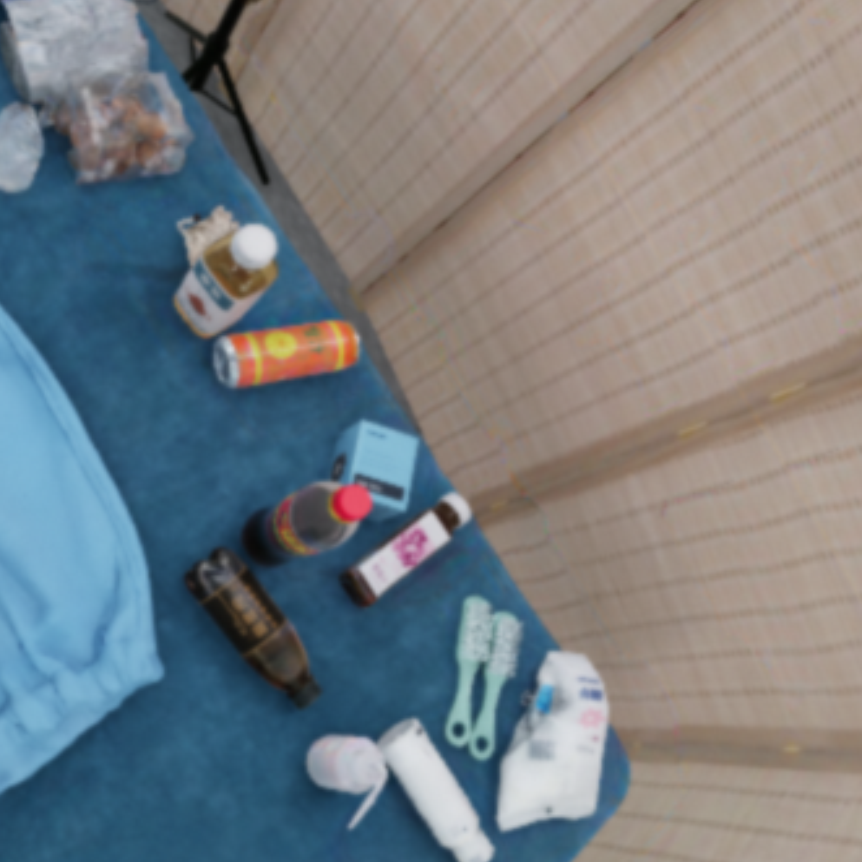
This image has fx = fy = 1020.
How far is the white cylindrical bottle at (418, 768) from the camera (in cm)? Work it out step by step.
True size ≈ 13.8 cm
Endpoints: (393, 727), (465, 842)
Size in pixels = sqrt((465 - 393)^2 + (842 - 727)^2) = 136 px
Distance from the camera = focal length * true size / size in pixels = 1020 * 13.8 / 136 = 103.5 cm
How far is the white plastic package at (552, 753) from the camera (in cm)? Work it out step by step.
True size ≈ 18.7 cm
Endpoints: (543, 820), (567, 651)
Size in pixels = sqrt((567 - 543)^2 + (820 - 651)^2) = 171 px
Distance from the camera = focal length * true size / size in pixels = 1020 * 18.7 / 171 = 111.5 cm
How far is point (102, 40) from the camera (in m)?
1.06
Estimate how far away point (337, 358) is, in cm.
111.7
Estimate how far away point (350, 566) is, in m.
1.10
